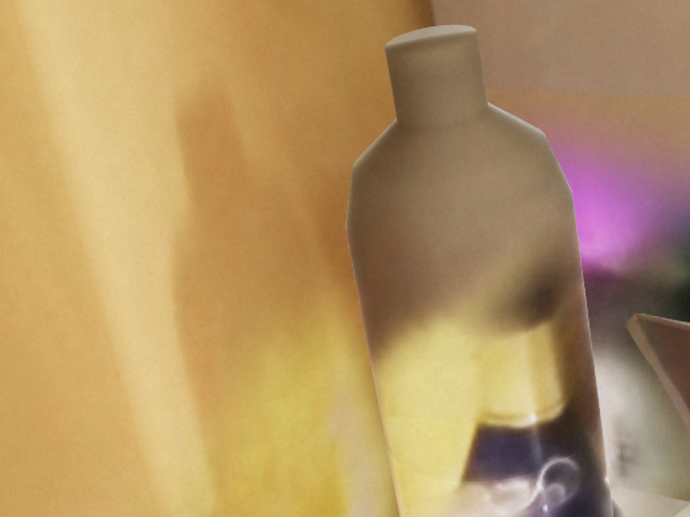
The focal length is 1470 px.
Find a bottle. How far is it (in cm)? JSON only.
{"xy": [439, 347], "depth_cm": 47.6}
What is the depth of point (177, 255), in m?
0.530
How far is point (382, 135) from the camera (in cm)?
48.4
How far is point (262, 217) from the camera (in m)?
0.577
